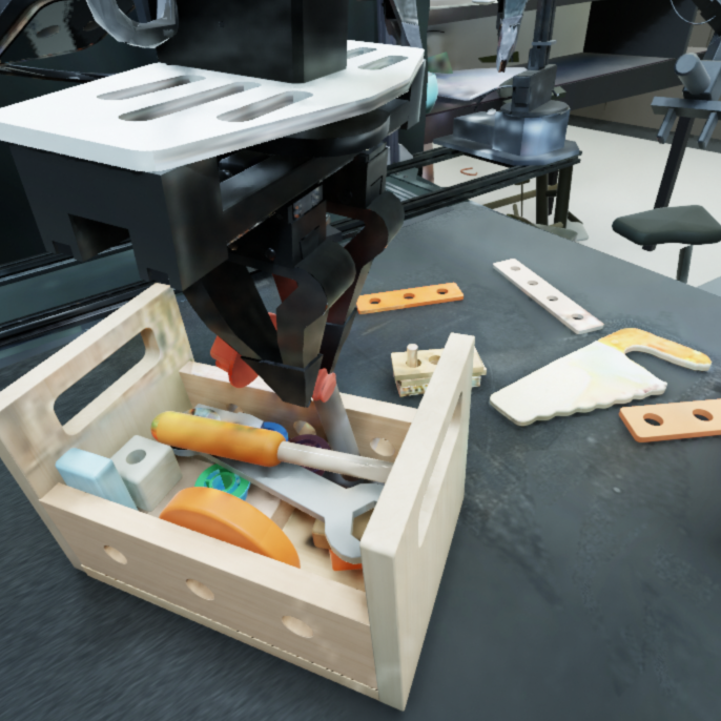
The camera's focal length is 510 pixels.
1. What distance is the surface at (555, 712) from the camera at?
24 centimetres.
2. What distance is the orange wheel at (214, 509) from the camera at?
23 centimetres.
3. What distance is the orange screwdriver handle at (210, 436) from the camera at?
29 centimetres.
